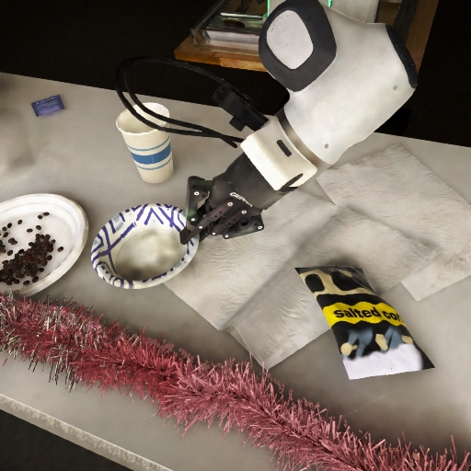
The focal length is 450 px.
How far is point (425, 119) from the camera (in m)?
2.222
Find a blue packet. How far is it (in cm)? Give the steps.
Pixel: (50, 105)
Edge pixels: (33, 110), (62, 101)
Apparent span = √((62 − 33)² + (110 − 101)²) = 30 px
Physical span ≈ 6.4 cm
Depth = focal length × physical span ÷ apparent span = 450 × 6.4 ÷ 30 = 96.0 cm
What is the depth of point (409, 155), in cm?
79.1
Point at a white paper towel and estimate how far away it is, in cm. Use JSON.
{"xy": [390, 189], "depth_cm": 73.8}
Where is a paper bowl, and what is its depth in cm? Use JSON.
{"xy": [139, 259], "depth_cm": 64.2}
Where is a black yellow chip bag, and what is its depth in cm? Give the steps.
Pixel: (354, 303)
Edge pixels: (339, 265), (392, 374)
Apparent span = √((392 − 339)² + (374 − 265)²) = 121 px
Physical span ≈ 15.1 cm
Depth = focal length × physical span ÷ apparent span = 450 × 15.1 ÷ 121 = 56.2 cm
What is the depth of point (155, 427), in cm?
51.7
